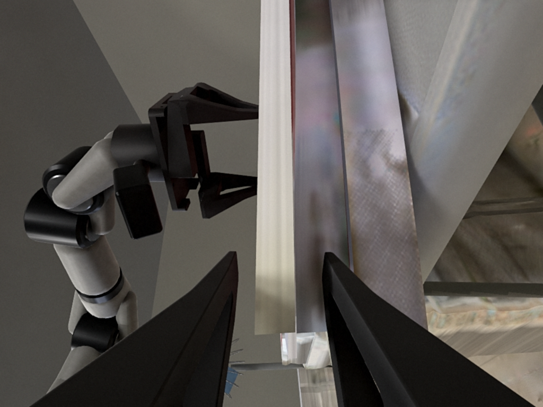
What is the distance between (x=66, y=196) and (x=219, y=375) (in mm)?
257

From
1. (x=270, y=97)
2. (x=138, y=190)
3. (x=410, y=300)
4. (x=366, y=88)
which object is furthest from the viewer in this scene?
(x=138, y=190)

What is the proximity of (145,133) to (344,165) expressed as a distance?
193mm

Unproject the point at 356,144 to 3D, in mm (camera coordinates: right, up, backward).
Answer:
(45, 32, -157)

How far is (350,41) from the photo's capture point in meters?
0.174

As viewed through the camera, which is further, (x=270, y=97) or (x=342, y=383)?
(x=270, y=97)

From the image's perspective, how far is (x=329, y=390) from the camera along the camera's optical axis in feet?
5.493

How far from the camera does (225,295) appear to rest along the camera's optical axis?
0.299 feet

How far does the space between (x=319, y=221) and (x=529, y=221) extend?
0.933 meters

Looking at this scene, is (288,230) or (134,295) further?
(134,295)

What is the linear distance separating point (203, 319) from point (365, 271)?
0.310 ft

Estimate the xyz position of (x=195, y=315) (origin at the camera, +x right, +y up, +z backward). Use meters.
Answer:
(-0.017, -0.026, -0.067)

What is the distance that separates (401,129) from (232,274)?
0.395ft

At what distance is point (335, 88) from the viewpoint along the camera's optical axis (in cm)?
17.3

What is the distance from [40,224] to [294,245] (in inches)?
11.67

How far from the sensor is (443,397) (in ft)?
0.149

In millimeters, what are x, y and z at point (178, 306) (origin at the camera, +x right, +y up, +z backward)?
(-23, -25, -72)

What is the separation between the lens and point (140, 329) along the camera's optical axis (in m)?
0.062

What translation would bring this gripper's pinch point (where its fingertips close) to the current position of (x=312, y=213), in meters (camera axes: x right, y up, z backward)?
(0.018, 0.018, -0.041)

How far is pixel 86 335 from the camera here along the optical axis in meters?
0.475

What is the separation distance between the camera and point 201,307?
0.071 meters

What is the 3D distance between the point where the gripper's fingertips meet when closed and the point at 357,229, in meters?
0.050

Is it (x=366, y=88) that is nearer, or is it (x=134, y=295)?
(x=366, y=88)

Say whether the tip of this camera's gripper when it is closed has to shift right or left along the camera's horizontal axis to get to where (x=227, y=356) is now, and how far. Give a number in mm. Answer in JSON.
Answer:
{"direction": "left", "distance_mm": 18}

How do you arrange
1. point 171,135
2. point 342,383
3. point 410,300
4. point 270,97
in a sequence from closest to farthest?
point 342,383 → point 270,97 → point 410,300 → point 171,135

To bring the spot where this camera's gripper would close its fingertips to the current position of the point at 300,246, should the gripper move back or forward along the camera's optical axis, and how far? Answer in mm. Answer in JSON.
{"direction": "forward", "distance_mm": 37}

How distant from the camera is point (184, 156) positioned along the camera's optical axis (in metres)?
0.258
